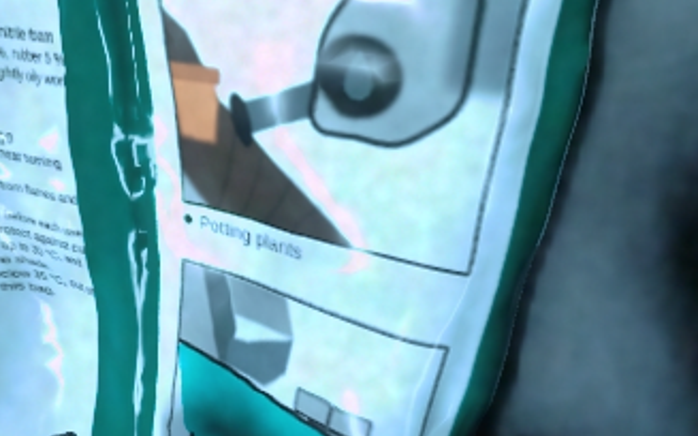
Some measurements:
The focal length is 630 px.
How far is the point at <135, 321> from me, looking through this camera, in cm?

11.5

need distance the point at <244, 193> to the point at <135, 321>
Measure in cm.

3.9

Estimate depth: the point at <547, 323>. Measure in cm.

9.4

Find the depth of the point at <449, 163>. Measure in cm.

8.0

